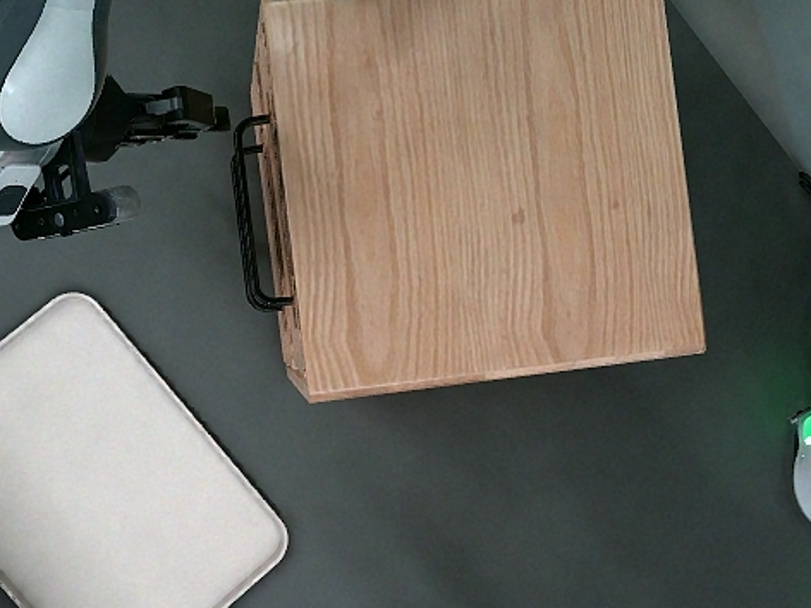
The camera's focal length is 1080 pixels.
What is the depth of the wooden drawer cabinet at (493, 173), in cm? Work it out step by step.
Real size ≈ 38.8 cm
Edge pixels: (235, 206), (681, 150)
Size in the image = √((681 - 235)² + (206 - 150)²) = 450 px
Distance = focal length × real size / size in the image = 1080 × 38.8 / 450 = 93.1 cm
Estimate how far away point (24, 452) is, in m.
1.165
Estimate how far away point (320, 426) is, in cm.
122.3
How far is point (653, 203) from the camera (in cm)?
92.9
